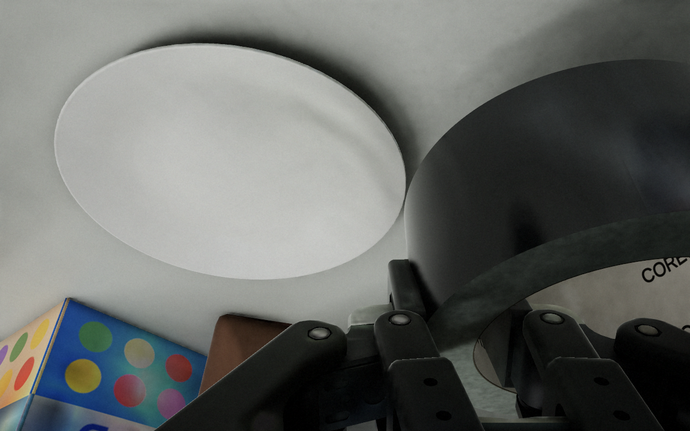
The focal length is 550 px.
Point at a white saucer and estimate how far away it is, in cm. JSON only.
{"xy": [225, 188], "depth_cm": 25.0}
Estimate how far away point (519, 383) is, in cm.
13.0
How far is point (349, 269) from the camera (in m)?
0.311
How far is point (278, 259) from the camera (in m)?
0.282
